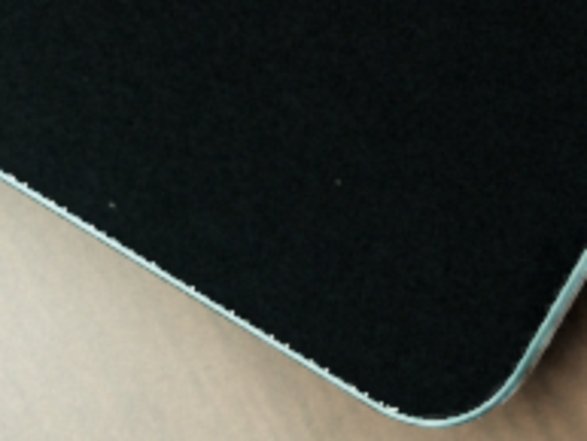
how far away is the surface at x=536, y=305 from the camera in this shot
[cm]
Maybe 24.0 centimetres.
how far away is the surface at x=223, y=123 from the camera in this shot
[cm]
Maybe 24.9 centimetres.
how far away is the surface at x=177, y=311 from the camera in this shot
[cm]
Maybe 26.5 centimetres.
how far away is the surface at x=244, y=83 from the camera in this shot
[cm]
Maybe 24.8 centimetres.
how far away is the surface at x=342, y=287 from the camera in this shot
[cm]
Maybe 24.6 centimetres.
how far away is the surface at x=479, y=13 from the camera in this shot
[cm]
Maybe 24.0 centimetres.
